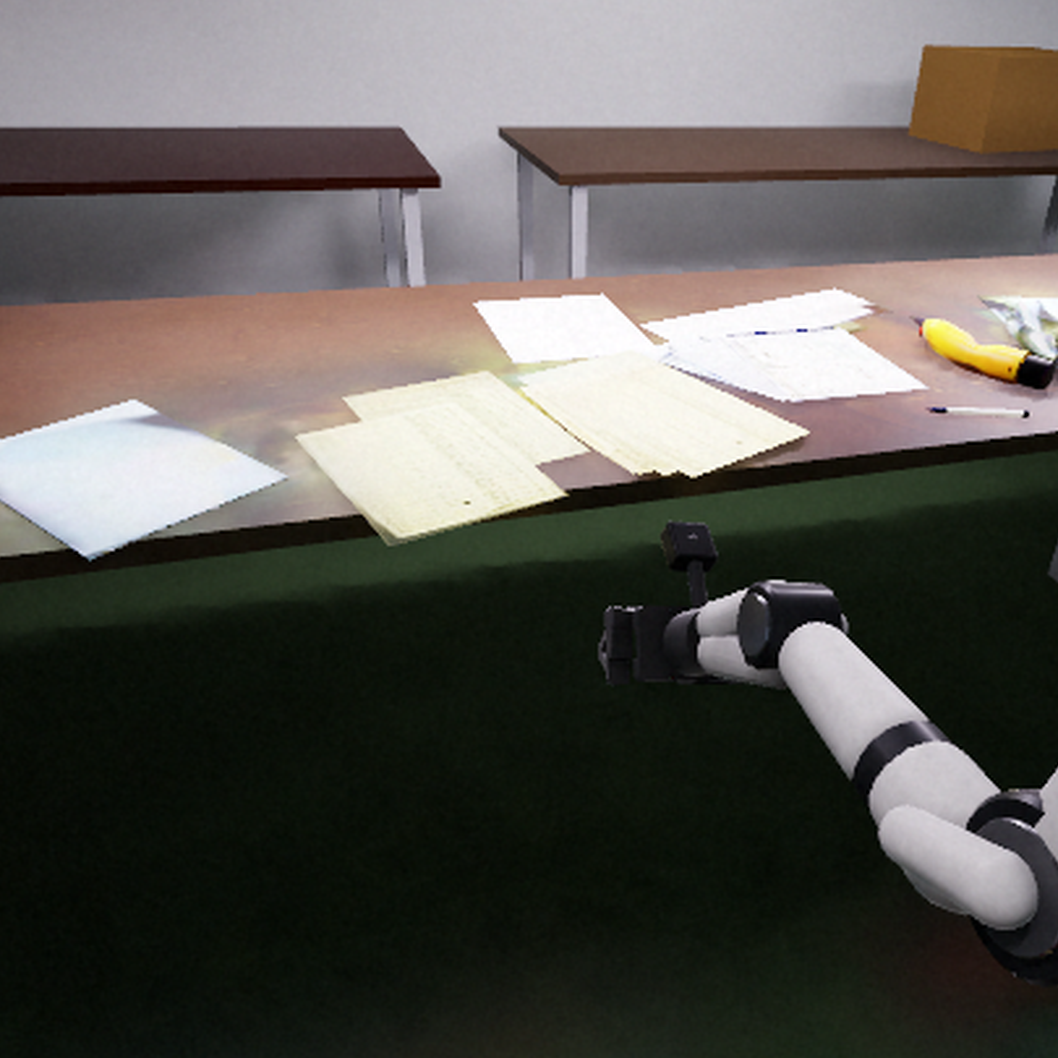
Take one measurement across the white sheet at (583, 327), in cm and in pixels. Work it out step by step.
Actual span ≈ 21.6 cm
Edge pixels: (494, 333), (634, 324)
Span in the image = √((634 − 494)² + (333 − 324)²) = 140 px
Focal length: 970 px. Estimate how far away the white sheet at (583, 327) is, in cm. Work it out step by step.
Depth = focal length × actual span ÷ span in the image = 970 × 21.6 ÷ 140 = 149.7 cm
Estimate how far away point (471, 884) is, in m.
1.586
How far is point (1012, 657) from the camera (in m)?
2.191
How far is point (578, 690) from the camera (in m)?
2.014
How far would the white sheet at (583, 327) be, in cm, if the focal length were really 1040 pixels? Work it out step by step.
Depth = focal length × actual span ÷ span in the image = 1040 × 21.6 ÷ 140 = 160.5 cm
